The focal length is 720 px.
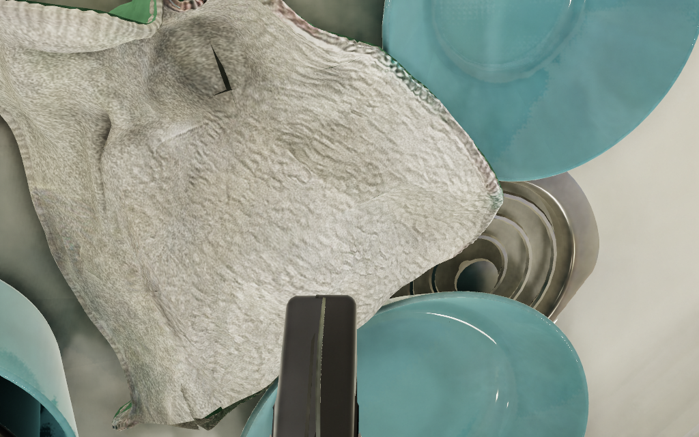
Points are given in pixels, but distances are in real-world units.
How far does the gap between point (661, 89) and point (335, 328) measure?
15.8 cm

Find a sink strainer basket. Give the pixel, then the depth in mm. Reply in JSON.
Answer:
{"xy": [476, 270], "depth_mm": 281}

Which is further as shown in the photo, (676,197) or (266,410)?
(676,197)

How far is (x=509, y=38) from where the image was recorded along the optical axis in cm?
23.7

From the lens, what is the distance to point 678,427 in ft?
1.04

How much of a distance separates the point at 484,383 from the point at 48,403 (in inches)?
7.19

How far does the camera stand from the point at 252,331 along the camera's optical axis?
20.5cm

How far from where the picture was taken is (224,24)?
0.636 ft

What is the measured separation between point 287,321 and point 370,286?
10.0 cm

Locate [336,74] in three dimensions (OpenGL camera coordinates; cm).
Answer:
(-0.3, 3.8, -19.0)

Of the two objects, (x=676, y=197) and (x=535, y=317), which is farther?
(x=676, y=197)

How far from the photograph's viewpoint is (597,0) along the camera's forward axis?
0.23 meters

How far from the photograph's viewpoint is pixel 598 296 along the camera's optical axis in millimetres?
306

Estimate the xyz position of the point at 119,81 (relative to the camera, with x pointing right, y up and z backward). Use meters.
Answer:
(-0.056, 0.033, -0.176)

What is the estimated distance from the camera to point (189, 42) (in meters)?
0.20

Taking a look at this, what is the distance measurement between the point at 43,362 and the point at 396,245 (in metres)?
0.11

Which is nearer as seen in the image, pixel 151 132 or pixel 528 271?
pixel 151 132

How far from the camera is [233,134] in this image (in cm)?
20.2
